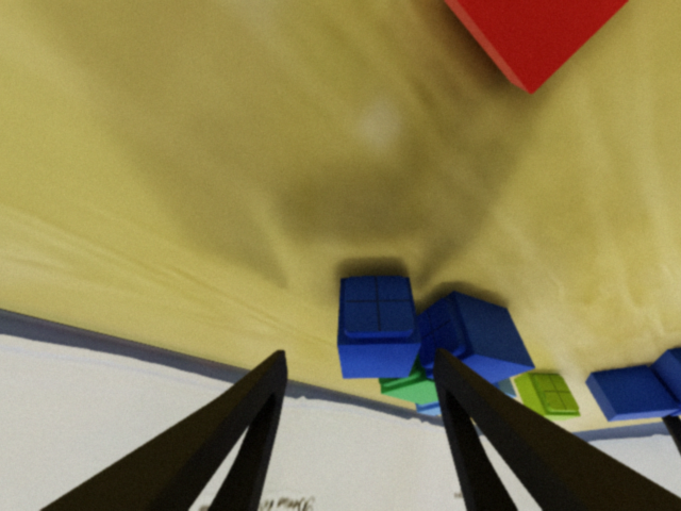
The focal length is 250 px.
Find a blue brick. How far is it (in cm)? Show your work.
Pixel: (368, 350)
Edge pixels: (338, 327), (419, 327)
Apparent span = 419 - 338 = 81 px
Actual span ≈ 3.2 cm
Distance = focal length × actual span / apparent span = 250 × 3.2 / 81 = 9.9 cm
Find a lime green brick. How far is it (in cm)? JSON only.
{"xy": [543, 389], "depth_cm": 20.1}
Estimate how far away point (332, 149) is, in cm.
7.1
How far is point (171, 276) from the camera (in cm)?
11.1
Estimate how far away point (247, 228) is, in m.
0.09
